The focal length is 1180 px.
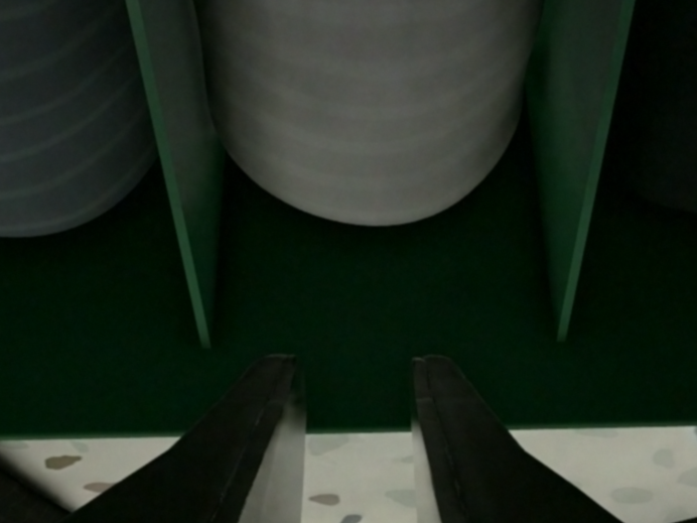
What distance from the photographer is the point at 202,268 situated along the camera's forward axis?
0.627 ft

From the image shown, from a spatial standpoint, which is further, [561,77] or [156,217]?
[156,217]

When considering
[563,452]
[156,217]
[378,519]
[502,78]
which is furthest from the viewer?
[378,519]

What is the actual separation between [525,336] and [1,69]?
0.306 ft

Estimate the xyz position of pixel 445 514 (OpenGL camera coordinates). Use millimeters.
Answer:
(8, -20, -94)

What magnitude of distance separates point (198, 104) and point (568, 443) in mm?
221

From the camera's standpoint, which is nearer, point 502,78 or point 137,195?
point 502,78

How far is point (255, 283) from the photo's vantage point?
206 mm

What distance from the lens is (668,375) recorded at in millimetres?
194

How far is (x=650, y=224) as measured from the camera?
0.211 metres

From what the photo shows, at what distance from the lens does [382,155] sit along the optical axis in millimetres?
182

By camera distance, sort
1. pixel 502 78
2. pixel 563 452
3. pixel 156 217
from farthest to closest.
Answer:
pixel 563 452
pixel 156 217
pixel 502 78

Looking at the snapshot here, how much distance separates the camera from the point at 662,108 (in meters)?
0.179

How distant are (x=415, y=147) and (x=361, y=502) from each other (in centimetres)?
24.1

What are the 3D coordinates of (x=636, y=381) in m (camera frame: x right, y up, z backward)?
(0.048, -0.020, -0.193)

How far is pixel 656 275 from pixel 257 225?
0.071 meters

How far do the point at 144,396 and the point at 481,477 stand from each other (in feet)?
0.335

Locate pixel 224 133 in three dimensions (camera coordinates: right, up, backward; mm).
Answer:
(-21, 21, -195)

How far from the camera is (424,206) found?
192 mm

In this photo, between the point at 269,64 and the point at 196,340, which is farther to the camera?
the point at 196,340

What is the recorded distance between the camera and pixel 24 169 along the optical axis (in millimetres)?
185

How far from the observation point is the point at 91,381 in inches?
7.72

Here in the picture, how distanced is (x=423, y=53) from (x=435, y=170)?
0.026 metres
